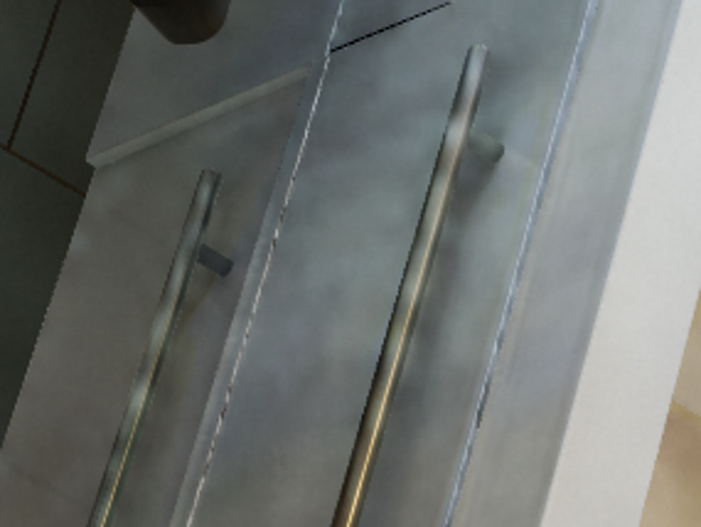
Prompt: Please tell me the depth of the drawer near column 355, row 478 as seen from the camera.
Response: 2.00 m

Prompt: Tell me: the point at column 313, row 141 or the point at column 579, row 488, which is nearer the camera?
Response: The point at column 579, row 488

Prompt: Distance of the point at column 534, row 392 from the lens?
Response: 1.97 m

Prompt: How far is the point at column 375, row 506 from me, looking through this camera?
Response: 2.03 m

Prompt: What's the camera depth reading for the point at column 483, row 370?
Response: 2.01 m

